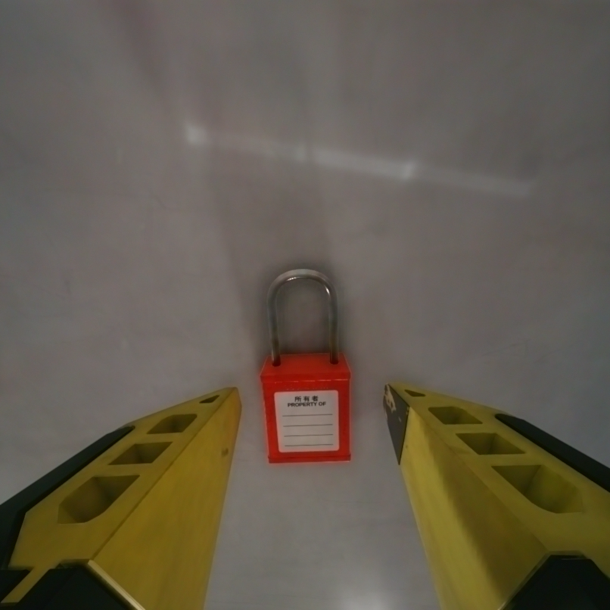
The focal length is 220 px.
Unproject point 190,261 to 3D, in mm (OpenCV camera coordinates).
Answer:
(-53, -20, 101)

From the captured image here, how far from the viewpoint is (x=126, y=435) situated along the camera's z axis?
6.0 cm

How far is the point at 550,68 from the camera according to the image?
84 mm

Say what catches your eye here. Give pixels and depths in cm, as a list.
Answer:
- red padlock (301, 430): 9.6 cm

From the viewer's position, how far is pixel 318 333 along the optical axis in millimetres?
108

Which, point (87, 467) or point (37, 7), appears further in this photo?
point (37, 7)

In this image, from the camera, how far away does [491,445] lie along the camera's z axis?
0.184ft

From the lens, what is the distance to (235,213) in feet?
0.317

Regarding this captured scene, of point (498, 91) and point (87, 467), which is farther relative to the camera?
point (498, 91)

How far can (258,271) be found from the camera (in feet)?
0.334

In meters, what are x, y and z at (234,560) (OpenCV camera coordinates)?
(-0.046, 0.165, 0.141)

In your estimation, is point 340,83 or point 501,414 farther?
point 340,83

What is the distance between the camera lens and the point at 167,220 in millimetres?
97

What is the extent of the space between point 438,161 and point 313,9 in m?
0.073

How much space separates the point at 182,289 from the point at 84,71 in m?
0.091

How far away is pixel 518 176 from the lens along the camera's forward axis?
0.092 m

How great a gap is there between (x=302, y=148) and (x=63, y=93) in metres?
0.098

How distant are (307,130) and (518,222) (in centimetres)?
10.0
